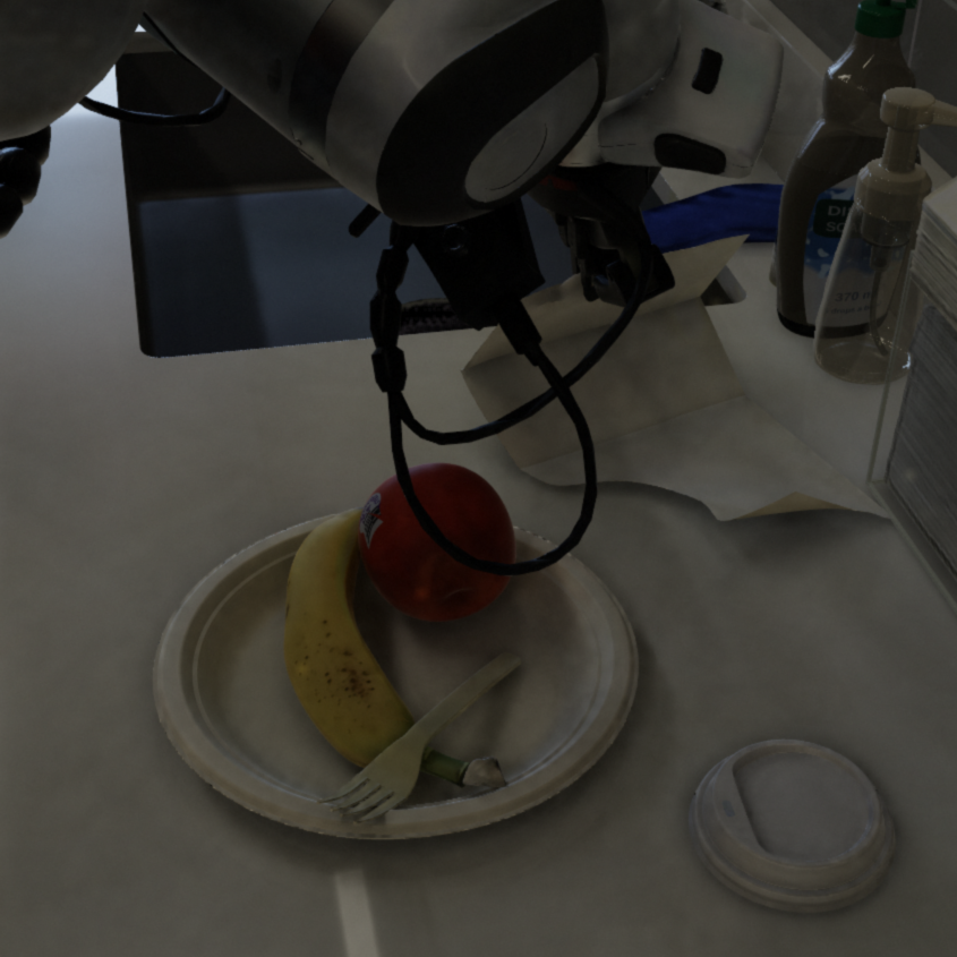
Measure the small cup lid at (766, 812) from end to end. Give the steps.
Real size ~ 9.0 cm
Endpoints: (702, 780), (887, 873)
Size in pixels = sqrt((887 - 702)**2 + (873 - 780)**2) = 207 px
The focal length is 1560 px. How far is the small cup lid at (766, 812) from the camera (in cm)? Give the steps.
Distance = focal length * real size / size in pixels = 1560 * 9.0 / 207 = 67.8 cm
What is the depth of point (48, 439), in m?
0.901
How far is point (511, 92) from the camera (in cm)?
54.9
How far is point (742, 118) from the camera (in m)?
0.663
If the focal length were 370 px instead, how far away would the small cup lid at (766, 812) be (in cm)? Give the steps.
Distance = focal length * real size / size in pixels = 370 * 9.0 / 207 = 16.1 cm
